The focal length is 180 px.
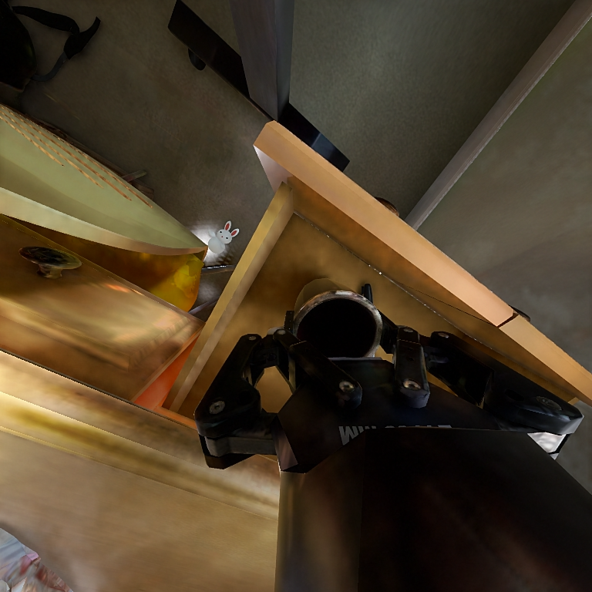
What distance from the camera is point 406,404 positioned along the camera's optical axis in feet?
0.22

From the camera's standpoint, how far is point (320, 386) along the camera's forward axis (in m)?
0.07

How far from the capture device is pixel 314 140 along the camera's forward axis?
1.808ft

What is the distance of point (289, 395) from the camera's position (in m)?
0.29

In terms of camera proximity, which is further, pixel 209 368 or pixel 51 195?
pixel 209 368

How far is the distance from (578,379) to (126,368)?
1.102ft

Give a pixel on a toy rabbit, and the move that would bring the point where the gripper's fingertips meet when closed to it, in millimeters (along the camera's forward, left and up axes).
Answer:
[220,246], offset (542, 341, 221)

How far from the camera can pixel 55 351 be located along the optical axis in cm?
12.1

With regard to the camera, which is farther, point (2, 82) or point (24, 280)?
point (2, 82)

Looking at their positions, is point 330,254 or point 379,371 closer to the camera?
point 379,371

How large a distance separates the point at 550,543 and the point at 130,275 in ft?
1.43

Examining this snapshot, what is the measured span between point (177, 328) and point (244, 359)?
145 millimetres

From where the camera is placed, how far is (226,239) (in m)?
0.70

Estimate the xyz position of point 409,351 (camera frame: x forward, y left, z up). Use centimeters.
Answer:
(8.9, -5.8, -2.8)

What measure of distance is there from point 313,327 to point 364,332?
2.56 inches

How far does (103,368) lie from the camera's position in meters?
0.13

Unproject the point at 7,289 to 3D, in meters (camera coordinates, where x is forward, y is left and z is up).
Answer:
(0.130, 0.214, 0.005)

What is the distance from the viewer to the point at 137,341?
6.00 inches
